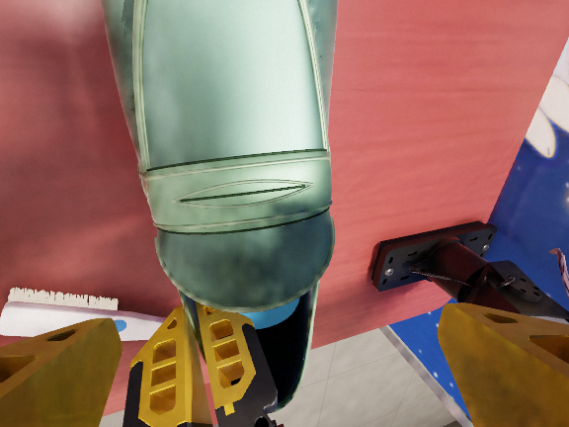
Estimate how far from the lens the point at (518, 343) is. 6.7cm
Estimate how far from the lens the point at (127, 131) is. 23.5cm
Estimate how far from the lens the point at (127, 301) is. 30.6cm
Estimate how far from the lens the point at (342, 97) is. 29.8cm
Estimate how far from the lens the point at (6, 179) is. 21.6cm
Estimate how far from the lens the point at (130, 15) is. 10.4cm
